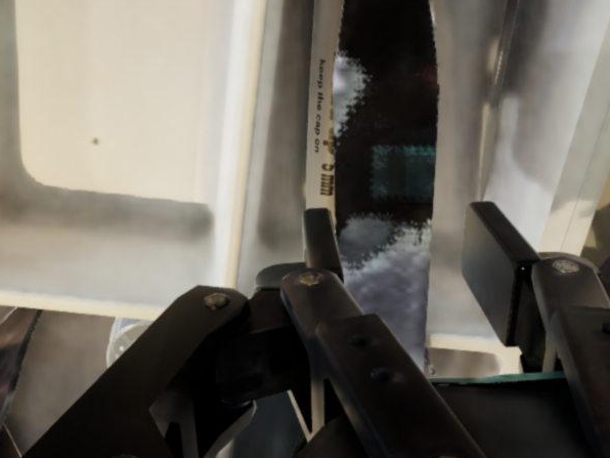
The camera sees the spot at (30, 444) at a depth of 0.264 meters.
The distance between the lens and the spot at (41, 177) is 0.218 meters.
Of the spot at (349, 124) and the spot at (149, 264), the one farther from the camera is the spot at (149, 264).
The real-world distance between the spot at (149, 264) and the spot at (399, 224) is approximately 0.083 meters.
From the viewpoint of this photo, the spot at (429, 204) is 0.179 meters away.
